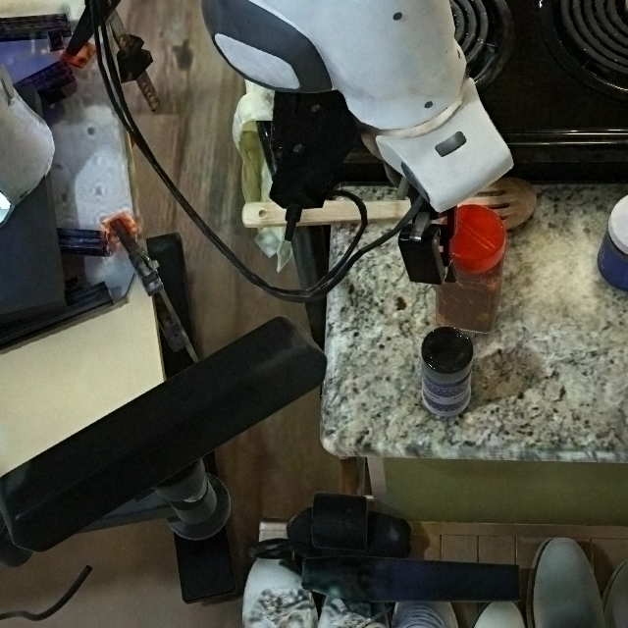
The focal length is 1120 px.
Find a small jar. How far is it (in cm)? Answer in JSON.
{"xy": [440, 395], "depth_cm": 99.2}
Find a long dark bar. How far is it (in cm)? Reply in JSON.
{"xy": [477, 586], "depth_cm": 128.3}
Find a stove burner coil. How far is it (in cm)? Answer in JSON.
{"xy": [622, 65], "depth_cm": 111.2}
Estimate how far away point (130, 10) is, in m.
2.394
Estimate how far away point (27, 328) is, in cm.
111.2
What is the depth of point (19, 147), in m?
1.124
